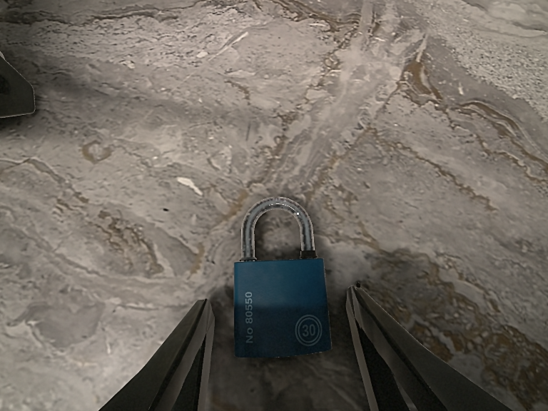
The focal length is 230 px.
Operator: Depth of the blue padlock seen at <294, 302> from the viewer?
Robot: 89 mm
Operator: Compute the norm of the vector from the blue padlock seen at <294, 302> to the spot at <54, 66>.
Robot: 176 mm
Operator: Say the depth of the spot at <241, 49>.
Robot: 136 mm
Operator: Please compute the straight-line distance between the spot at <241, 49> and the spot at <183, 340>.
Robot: 147 mm
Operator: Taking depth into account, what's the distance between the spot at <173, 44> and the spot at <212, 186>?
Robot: 90 mm
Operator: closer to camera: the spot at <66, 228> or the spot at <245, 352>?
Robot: the spot at <245, 352>
